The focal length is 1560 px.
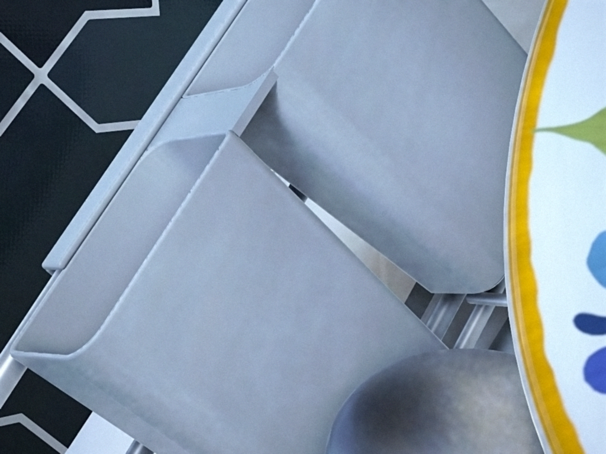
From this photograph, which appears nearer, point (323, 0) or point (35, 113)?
point (323, 0)

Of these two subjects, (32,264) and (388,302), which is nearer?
(388,302)

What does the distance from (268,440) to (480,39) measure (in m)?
0.129

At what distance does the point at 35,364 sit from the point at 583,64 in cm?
15.1

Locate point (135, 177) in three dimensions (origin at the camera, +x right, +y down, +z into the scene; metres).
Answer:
(-0.045, -0.013, 0.415)

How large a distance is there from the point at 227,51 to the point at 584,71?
0.380ft

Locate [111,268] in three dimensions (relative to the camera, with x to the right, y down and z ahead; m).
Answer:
(-0.050, 0.011, 0.408)

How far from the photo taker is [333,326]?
40.2 centimetres

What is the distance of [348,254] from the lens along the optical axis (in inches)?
15.96

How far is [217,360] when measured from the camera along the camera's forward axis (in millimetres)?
381

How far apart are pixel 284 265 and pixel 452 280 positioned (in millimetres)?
65

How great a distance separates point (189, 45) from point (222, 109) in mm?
237

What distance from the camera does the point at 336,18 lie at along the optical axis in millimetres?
406

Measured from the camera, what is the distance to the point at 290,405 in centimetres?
39.3

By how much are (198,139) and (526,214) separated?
0.094 meters

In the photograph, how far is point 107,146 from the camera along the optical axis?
0.610m

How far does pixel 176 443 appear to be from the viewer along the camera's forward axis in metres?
0.384

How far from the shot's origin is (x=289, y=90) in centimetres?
39.8

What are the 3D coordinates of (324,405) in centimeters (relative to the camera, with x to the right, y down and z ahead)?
(0.5, 4.6, 39.9)

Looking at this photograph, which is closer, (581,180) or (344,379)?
(581,180)

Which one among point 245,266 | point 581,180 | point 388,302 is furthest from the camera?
point 388,302

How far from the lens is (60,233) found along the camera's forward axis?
1.967 feet

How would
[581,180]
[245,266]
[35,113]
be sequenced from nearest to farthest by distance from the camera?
[581,180]
[245,266]
[35,113]
